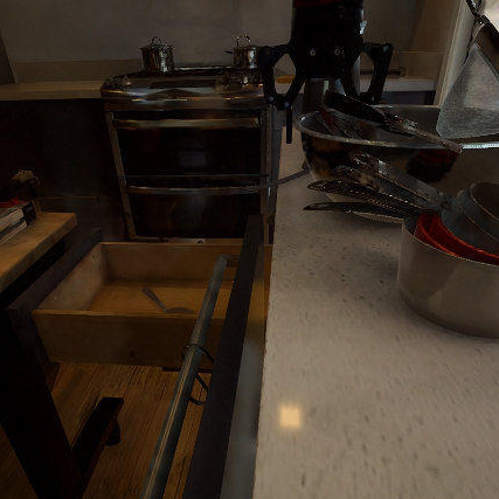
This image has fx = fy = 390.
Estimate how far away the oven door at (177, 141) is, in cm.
182.7
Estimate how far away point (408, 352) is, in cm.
19.6
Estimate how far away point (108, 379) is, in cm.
145.1
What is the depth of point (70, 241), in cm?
217.6
